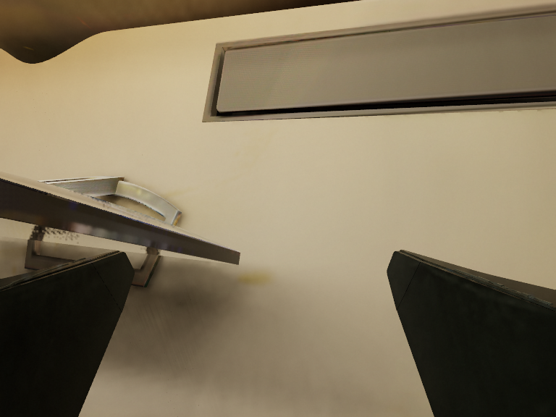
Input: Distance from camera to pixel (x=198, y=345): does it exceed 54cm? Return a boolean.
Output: false
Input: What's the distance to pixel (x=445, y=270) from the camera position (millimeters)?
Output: 78mm
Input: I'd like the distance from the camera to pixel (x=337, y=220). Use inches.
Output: 15.5in
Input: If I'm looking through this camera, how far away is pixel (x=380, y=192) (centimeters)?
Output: 39.0cm
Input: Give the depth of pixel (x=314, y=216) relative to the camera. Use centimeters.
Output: 40.0cm
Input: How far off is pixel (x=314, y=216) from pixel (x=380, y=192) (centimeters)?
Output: 8.0cm
